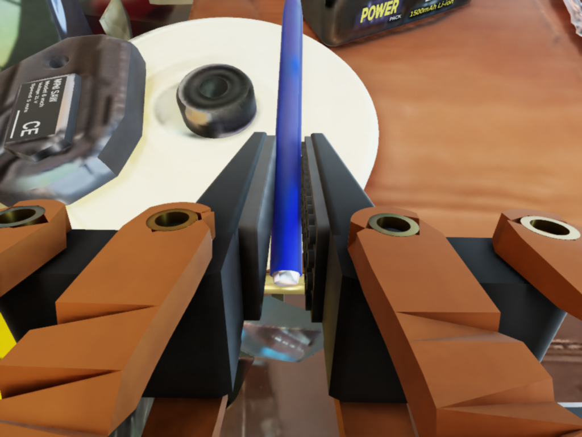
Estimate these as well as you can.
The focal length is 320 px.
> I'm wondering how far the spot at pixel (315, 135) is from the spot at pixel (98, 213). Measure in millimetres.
90 mm.
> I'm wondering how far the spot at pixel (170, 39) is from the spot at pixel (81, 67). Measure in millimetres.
55 mm.
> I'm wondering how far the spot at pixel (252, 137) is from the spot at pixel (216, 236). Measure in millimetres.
59 mm.
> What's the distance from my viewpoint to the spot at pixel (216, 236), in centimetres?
4 cm.
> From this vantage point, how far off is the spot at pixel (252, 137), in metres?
0.10 m.
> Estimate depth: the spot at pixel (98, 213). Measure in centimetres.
13 cm.
